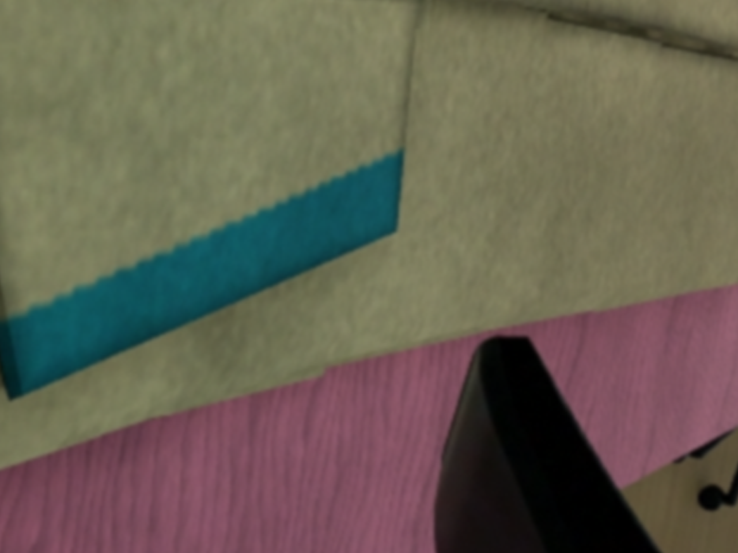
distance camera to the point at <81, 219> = 19.4 cm.
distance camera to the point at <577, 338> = 40.7 cm.
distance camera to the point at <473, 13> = 29.0 cm.
